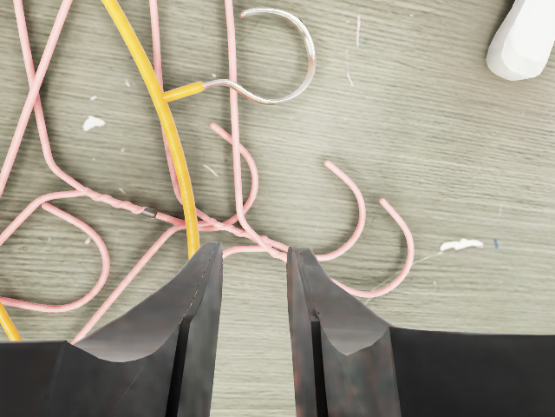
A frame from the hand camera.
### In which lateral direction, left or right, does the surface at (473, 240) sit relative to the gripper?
right

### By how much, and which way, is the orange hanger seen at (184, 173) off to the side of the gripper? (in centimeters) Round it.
4 left

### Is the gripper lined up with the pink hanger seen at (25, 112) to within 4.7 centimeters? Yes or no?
No

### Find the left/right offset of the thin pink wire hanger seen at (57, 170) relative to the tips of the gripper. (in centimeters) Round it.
10 left

